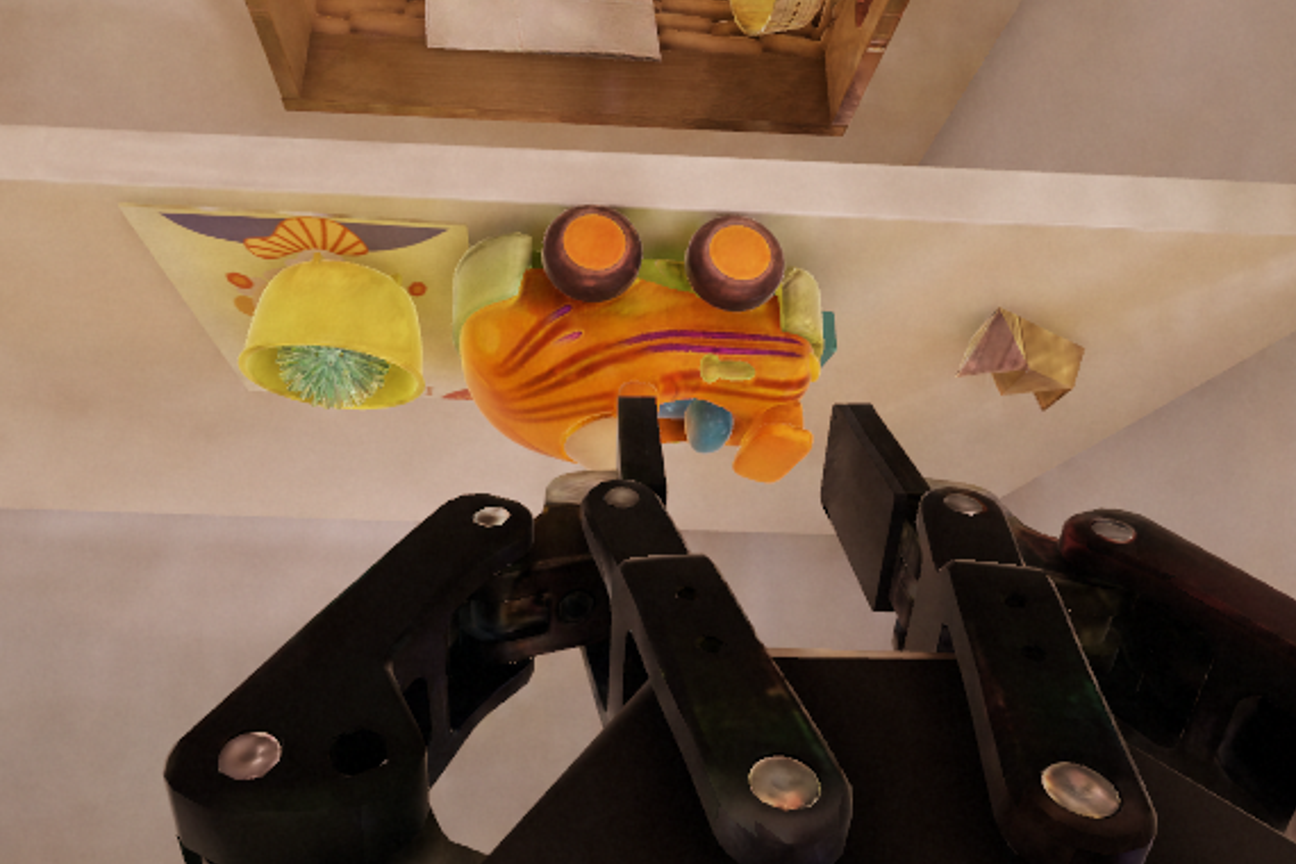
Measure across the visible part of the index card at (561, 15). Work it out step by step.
Real span ~ 12.1 cm
Edges: (425, 11), (654, 18)
Span in the image = sqrt((654 - 425)**2 + (18 - 11)**2) = 229 px
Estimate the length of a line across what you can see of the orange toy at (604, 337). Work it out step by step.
Real span ~ 12.3 cm
Edges: (452, 326), (832, 355)
Span in the image = sqrt((832 - 452)**2 + (355 - 326)**2) = 381 px
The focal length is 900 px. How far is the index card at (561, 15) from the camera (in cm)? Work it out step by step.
Distance = focal length * real span / span in the image = 900 * 12.1 / 229 = 47.6 cm
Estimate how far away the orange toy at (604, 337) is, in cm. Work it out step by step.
Distance = focal length * real span / span in the image = 900 * 12.3 / 381 = 29.1 cm
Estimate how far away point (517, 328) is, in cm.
26.3
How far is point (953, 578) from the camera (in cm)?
10.5
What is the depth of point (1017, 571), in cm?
10.5
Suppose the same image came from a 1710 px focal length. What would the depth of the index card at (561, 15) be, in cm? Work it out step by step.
Distance = focal length * real span / span in the image = 1710 * 12.1 / 229 = 90.4 cm
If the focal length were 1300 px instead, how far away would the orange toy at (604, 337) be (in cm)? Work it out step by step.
Distance = focal length * real span / span in the image = 1300 * 12.3 / 381 = 42.0 cm
